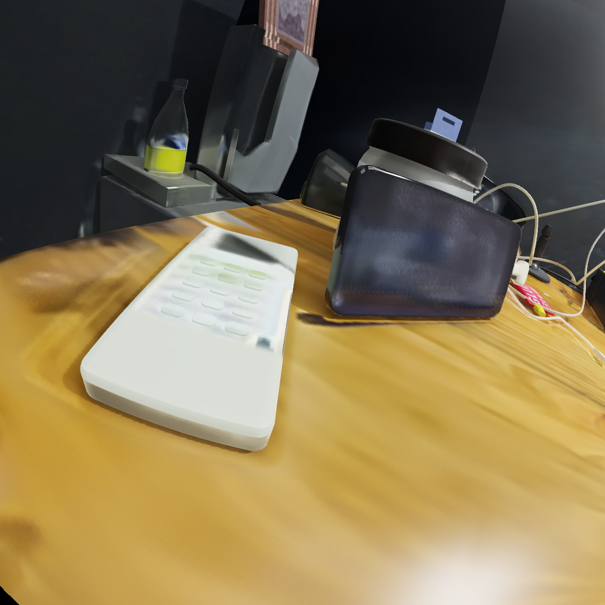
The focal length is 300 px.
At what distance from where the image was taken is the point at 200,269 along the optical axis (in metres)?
0.132

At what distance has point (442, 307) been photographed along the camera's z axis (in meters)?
0.183

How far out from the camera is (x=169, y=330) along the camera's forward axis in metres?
0.096

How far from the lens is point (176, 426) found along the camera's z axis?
0.078 m

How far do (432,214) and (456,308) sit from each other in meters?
0.072

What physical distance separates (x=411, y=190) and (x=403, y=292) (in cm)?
5.7

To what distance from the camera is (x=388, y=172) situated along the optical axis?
137 mm

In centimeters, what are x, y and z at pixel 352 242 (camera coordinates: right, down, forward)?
(2.5, -2.9, 14.4)

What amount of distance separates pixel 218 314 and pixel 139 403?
0.153 feet

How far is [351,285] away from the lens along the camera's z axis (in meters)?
0.153

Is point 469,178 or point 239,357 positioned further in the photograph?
point 469,178

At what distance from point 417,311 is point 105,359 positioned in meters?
0.163

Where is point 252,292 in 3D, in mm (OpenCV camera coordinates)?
(-22, -4, 131)

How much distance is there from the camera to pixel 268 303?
0.126 m

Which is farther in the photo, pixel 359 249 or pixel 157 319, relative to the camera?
pixel 359 249

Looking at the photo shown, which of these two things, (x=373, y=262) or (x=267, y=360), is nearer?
(x=267, y=360)

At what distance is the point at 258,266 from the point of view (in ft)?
0.499
